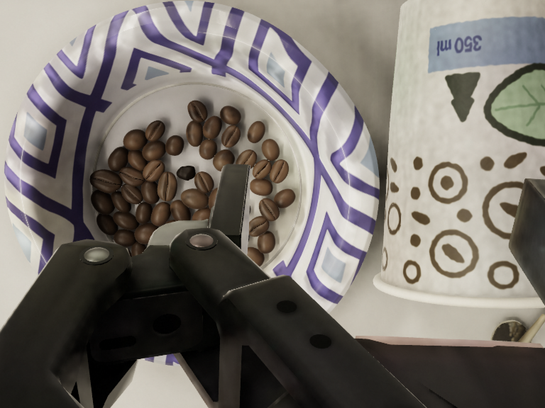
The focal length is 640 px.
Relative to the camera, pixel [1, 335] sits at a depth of 3.7 inches.
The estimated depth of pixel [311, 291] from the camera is 10.5 inches.
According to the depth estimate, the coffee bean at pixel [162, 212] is 11.5 inches from the camera.
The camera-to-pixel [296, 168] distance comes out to 11.5 inches.
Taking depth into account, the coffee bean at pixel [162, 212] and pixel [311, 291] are 3.1 inches apart.
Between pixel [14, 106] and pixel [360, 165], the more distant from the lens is pixel [14, 106].
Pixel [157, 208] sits 11.5 inches from the camera.
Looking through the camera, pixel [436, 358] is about 3.9 inches away.
